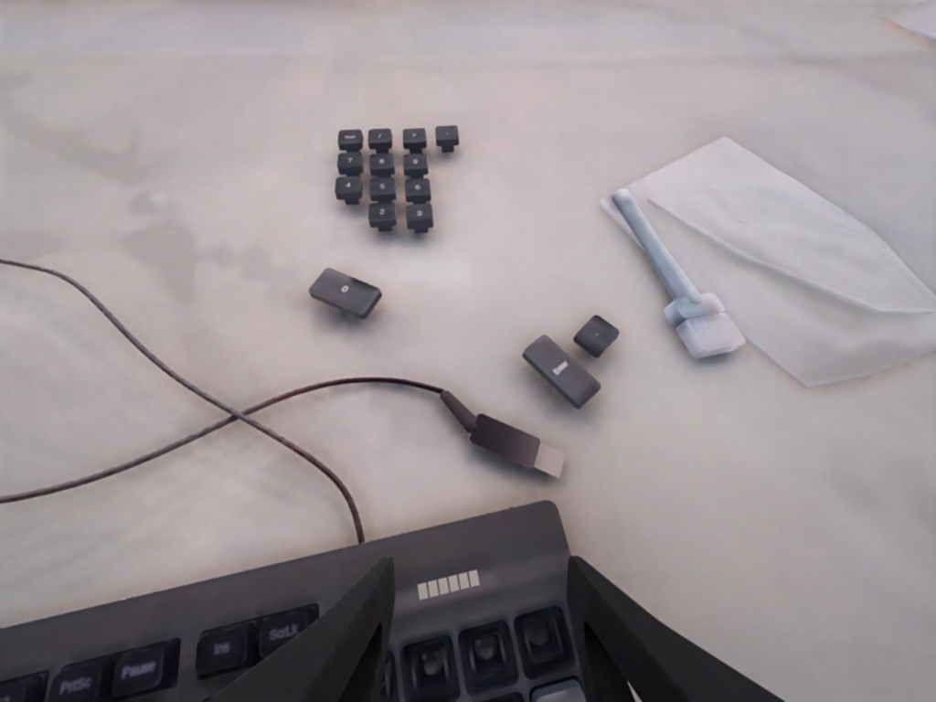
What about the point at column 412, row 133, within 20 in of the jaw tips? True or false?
true

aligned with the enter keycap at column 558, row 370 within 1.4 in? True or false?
false

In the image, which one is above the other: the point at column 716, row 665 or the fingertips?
the fingertips

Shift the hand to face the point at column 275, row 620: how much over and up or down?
2.6 in to the left and 1.1 in down

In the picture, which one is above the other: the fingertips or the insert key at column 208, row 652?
the fingertips

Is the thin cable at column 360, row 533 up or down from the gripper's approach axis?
down

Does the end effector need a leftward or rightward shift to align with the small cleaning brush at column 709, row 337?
right

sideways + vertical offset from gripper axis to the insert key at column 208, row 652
3.4 in to the left and 1.4 in down

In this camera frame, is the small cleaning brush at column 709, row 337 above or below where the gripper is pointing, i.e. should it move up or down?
up

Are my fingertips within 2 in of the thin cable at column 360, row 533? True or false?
false

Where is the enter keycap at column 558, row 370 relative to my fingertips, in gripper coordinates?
1.5 in to the right, 1.5 in up and 3.1 in forward

